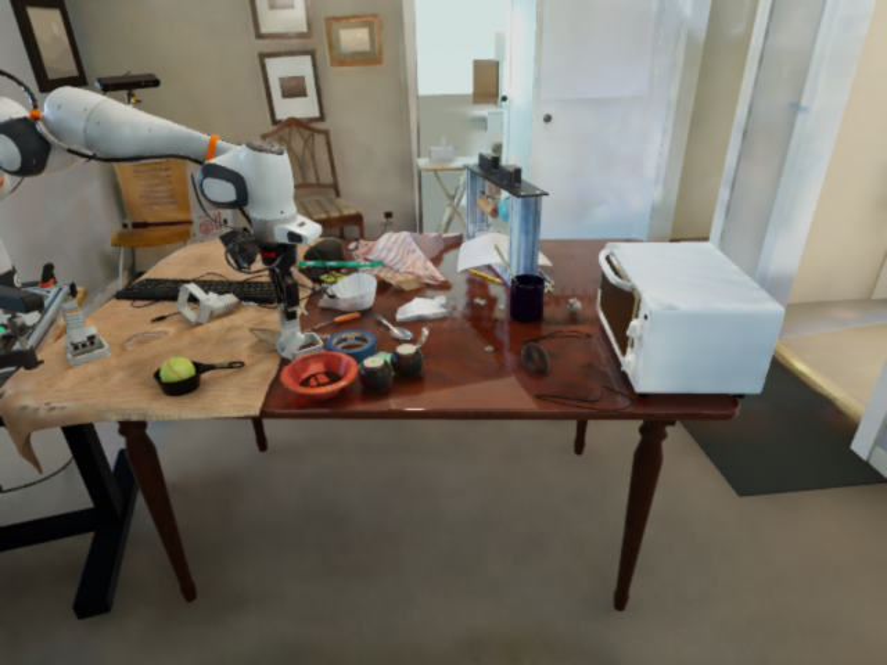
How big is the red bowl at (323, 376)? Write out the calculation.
Physical size: about 14.9 cm
Opposite edges: (279, 376), (356, 376)
Apparent size = 356 - 279 = 77 px
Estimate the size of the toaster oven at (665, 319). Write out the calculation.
Physical size: about 37.9 cm
Opposite edges: (601, 318), (781, 321)
Apparent size = sqrt((781 - 601)^2 + (321 - 318)^2) = 180 px
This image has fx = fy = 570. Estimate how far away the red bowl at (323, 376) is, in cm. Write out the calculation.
Depth = focal length * physical size / apparent size = 570 * 14.9 / 77 = 110.3 cm
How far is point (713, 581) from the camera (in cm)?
163.6
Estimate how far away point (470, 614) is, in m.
1.557
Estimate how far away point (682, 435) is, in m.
2.222
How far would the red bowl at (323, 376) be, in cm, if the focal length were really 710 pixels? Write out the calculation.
Depth = focal length * physical size / apparent size = 710 * 14.9 / 77 = 137.4 cm
